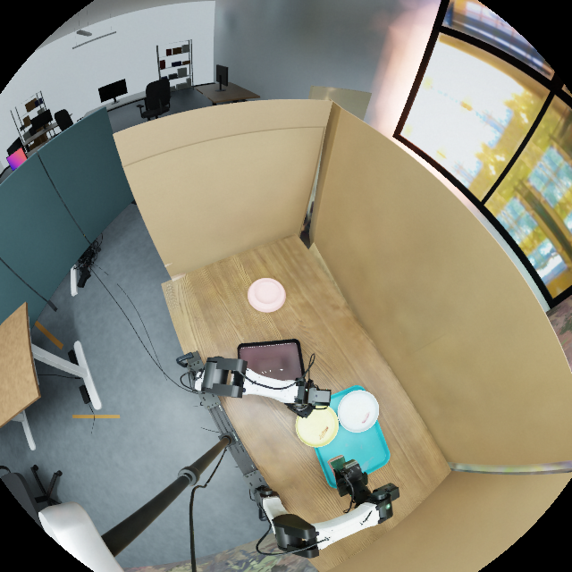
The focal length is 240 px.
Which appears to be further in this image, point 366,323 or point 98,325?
point 98,325

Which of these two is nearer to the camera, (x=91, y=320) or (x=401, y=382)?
(x=401, y=382)

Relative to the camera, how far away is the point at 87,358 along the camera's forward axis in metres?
1.44

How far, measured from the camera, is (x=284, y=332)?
3.450ft

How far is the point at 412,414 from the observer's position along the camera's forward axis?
2.943ft

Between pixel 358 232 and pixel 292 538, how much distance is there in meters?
1.03

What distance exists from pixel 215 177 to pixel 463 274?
883mm

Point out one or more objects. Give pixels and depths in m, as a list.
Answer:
- pink plate (262, 299): 1.096 m
- white plate (351, 407): 0.891 m

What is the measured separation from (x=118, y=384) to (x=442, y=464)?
7.144 feet

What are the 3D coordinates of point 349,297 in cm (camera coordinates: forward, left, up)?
(115.7, -32.0, -5.6)

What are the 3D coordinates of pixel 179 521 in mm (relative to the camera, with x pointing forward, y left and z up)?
(949, 752, -1658)

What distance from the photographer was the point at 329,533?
311 millimetres

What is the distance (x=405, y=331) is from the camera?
844 millimetres

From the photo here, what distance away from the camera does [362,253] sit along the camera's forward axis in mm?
943

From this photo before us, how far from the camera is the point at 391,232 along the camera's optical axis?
753mm

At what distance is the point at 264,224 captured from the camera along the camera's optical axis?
1177mm

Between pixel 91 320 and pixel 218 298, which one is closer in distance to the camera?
pixel 218 298

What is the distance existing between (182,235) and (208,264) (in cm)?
27.5
